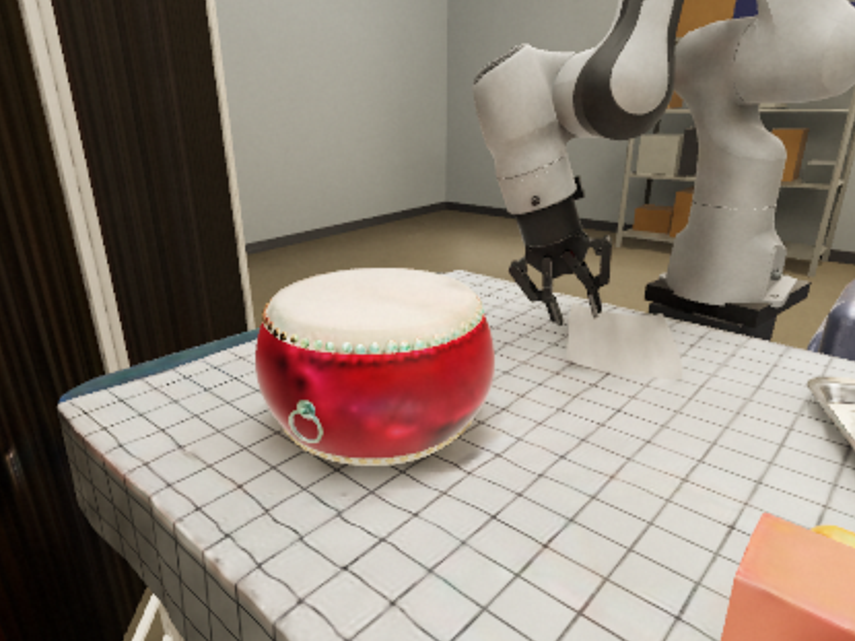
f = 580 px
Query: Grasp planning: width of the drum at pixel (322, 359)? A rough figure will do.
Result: Best guess: 22 centimeters.
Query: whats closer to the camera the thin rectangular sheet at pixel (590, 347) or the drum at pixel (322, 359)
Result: The drum, by the look of it.
